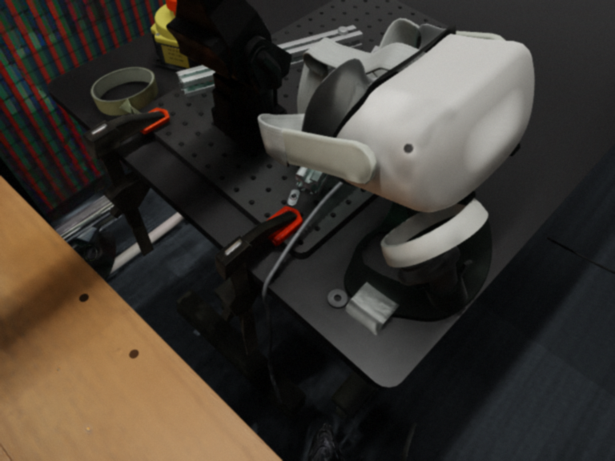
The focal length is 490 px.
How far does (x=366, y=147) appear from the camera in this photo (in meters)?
0.337

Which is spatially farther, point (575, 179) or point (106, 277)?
point (106, 277)

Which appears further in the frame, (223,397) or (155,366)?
(223,397)

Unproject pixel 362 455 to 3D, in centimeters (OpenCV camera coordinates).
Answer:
(12.7, 52.1, 113.6)

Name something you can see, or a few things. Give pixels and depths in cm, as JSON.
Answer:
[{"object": "white vr headset", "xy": [409, 139], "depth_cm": 32.2}, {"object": "white ring", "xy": [436, 244], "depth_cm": 36.3}]

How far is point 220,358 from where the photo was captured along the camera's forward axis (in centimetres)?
132.5

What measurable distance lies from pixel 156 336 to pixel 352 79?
282mm

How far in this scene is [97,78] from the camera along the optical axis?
683 millimetres

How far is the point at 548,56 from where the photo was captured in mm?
732

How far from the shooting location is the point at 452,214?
43.6 centimetres

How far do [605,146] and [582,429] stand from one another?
91.7cm

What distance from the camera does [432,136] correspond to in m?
0.320

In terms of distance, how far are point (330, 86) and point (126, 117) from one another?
0.312m

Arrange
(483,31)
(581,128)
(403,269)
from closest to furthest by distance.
(403,269), (581,128), (483,31)

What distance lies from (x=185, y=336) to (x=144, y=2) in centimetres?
88.6

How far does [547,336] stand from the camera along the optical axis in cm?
138.0

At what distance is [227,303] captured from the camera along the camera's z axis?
0.530 meters

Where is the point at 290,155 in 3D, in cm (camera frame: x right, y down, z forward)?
(-1.4, -6.1, 39.9)
